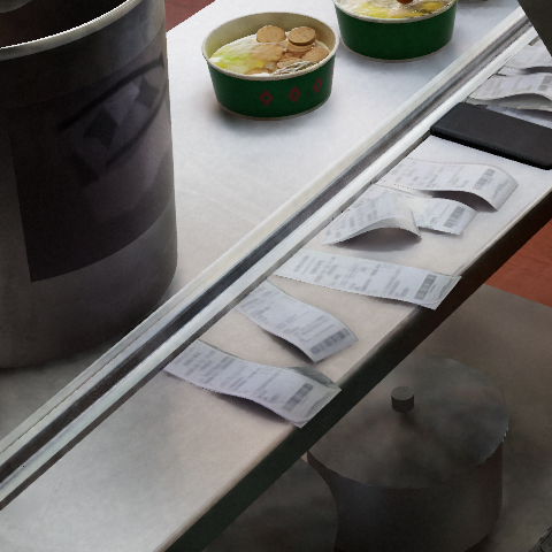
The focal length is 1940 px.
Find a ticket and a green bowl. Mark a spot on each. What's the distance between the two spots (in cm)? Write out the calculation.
Ticket: pixel (304, 262), depth ≈ 205.1 cm
Green bowl: pixel (314, 83), depth ≈ 228.1 cm
Gap in the image plane ≈ 21.2 cm
Depth gap = 228.1 − 205.1 = 23.0 cm
Straight-line distance = √(gap in the image plane² + depth gap²) = √(21.2² + 23.0²) = 31.3 cm
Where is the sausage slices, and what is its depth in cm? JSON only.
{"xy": [307, 37], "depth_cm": 234.0}
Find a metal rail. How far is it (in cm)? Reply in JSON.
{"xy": [317, 212], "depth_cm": 212.2}
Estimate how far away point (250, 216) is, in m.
2.128
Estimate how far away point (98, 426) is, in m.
1.845
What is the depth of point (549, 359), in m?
2.960
